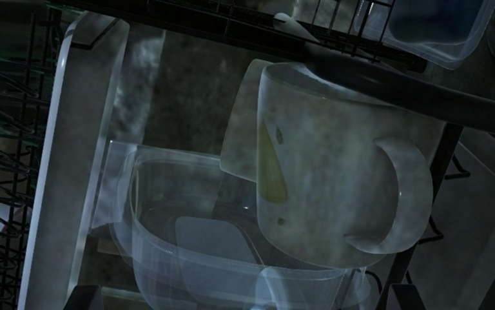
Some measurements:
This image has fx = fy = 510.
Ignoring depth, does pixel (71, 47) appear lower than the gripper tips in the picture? No
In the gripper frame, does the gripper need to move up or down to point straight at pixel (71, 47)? Up
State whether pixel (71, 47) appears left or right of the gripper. Left
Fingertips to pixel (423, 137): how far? 14.0 cm
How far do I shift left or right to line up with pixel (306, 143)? 3.1 cm right
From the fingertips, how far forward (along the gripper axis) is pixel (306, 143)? 10.7 cm
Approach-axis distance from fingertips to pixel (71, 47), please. 12.3 cm
